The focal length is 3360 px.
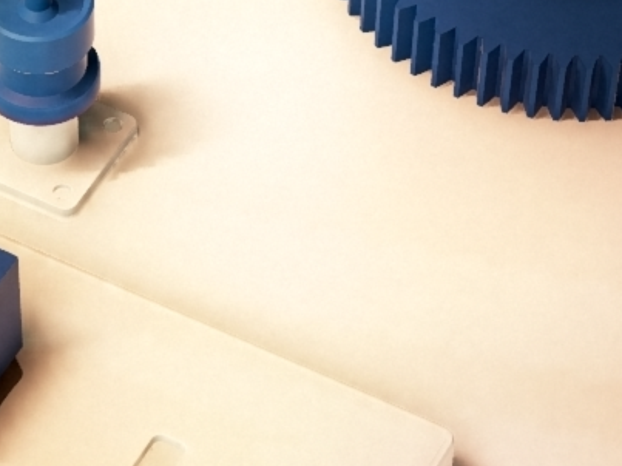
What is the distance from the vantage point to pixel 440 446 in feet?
1.236

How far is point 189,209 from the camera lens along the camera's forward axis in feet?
1.343

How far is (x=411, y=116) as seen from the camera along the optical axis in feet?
1.379

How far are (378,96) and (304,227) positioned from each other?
0.94 inches

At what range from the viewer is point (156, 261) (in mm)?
404

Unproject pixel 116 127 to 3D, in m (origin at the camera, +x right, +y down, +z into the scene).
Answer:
(-0.024, -0.013, 0.416)

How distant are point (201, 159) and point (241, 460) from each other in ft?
0.175

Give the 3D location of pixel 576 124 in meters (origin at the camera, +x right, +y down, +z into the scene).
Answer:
(0.033, -0.014, 0.420)

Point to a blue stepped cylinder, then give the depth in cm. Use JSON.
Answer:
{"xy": [37, 79], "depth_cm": 39.7}

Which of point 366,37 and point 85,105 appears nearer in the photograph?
point 85,105

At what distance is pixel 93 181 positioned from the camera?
0.409m

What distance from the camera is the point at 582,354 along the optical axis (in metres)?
0.397

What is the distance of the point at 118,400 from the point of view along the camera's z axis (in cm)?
37.9

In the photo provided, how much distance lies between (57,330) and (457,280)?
0.165ft

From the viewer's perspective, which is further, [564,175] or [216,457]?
[564,175]

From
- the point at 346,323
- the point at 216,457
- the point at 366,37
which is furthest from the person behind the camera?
the point at 366,37

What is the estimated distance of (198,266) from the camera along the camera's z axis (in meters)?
0.404

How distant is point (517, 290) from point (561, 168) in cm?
2.1
